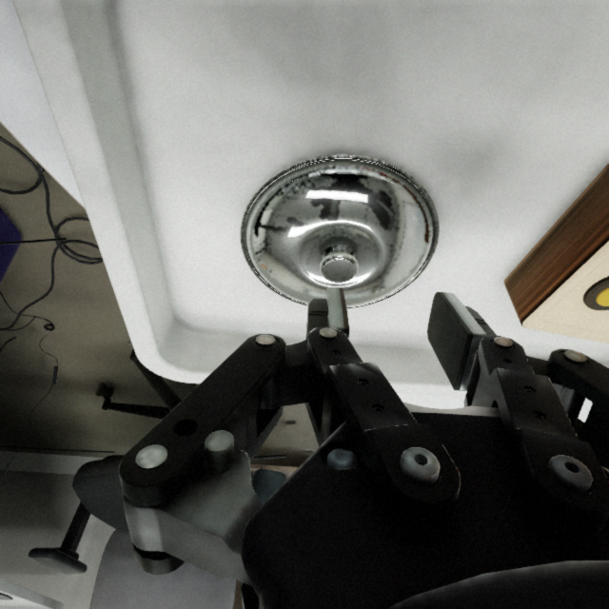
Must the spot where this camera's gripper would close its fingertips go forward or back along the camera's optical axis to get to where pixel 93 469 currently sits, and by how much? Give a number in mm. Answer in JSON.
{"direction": "forward", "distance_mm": 1118}

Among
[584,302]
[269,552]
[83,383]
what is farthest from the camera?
[83,383]

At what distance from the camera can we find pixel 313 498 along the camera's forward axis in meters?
0.07

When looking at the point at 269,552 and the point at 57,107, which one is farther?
the point at 57,107

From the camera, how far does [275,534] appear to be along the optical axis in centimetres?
6.7

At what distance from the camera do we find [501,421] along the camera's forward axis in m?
0.10

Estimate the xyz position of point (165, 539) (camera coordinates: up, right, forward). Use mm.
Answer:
(-44, -26, 78)

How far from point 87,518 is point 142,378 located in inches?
20.55

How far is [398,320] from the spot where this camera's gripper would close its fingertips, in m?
0.08

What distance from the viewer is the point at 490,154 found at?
0.17m

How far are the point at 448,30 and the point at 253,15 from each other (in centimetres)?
6.3

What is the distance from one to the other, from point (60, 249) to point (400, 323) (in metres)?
1.22

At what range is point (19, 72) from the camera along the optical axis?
14.9 cm

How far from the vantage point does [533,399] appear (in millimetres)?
93

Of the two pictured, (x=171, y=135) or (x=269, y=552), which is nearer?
(x=269, y=552)

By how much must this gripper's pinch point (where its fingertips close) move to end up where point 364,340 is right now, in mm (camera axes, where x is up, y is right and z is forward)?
(-20, 5, 91)

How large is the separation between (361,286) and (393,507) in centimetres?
14.8

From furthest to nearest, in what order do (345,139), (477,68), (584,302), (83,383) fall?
(83,383) > (584,302) > (345,139) > (477,68)

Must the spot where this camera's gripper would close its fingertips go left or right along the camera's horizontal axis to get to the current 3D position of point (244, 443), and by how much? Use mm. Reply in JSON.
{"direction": "left", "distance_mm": 48}

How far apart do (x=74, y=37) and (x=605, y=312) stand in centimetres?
23.2

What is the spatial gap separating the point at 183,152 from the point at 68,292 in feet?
4.45

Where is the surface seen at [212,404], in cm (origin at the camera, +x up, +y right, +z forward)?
(-2.2, -2.1, 9.3)

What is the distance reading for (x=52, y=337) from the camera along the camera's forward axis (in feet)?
4.95

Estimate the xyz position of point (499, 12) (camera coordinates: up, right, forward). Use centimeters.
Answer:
(9.2, 6.1, 13.1)

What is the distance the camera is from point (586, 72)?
0.14m

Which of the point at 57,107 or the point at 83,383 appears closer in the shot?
the point at 57,107

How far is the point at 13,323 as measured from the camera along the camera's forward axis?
4.718 ft
